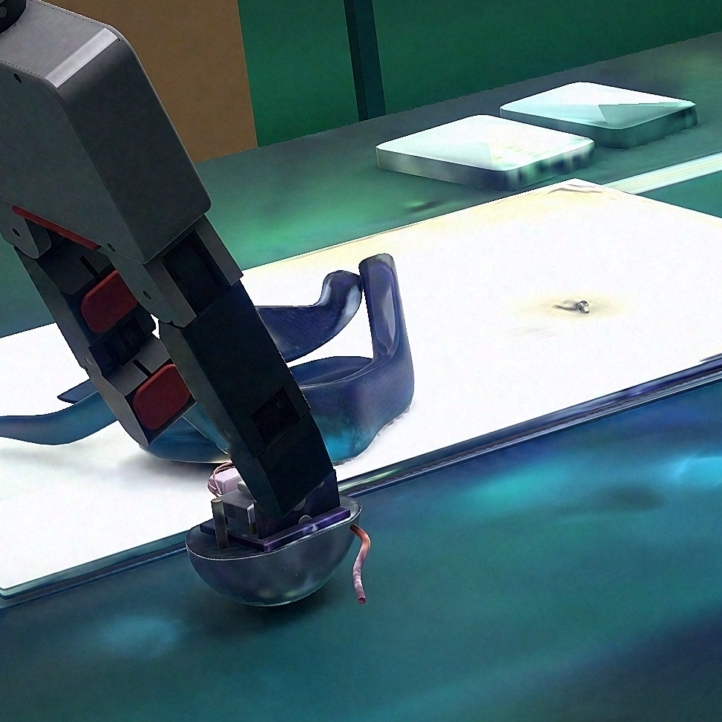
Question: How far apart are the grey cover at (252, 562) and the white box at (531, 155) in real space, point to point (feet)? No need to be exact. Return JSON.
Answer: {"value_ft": 3}

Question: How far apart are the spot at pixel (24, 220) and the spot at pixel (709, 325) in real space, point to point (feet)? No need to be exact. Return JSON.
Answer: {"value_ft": 2}

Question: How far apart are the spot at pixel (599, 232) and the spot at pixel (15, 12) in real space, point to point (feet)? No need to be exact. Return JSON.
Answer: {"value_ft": 3}

